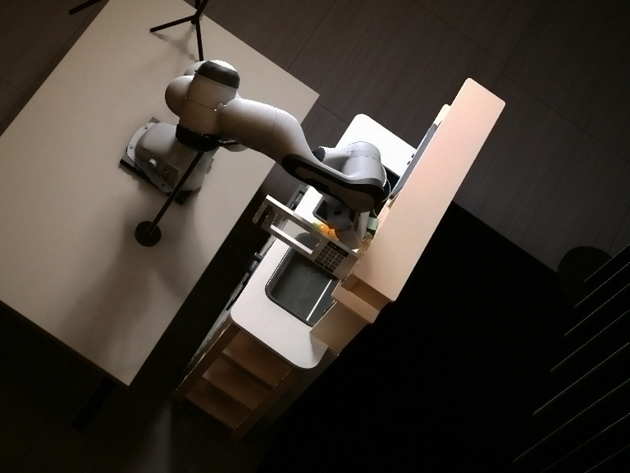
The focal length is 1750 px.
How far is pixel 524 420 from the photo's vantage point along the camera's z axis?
5.312 meters

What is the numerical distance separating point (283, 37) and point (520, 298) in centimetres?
112.7

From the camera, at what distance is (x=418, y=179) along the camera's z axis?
4360 mm

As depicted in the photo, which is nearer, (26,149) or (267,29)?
(26,149)

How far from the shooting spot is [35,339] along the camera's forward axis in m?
4.831

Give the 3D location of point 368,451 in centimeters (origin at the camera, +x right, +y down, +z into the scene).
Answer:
(15.5, 62.0, 506.0)

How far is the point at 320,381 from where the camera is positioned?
200.95 inches

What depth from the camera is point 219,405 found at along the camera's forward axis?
4.896 meters

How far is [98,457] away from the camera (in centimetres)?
474.3

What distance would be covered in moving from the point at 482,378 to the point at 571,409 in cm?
31.7

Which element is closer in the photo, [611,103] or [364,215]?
[364,215]

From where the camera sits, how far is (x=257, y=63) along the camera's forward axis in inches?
196.45

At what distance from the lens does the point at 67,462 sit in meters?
4.704

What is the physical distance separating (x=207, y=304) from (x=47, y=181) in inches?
28.98

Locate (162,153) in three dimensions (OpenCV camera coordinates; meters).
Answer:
(-0.400, -0.219, 4.607)

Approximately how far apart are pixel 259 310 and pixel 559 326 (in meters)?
1.382

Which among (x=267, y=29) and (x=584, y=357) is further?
(x=267, y=29)
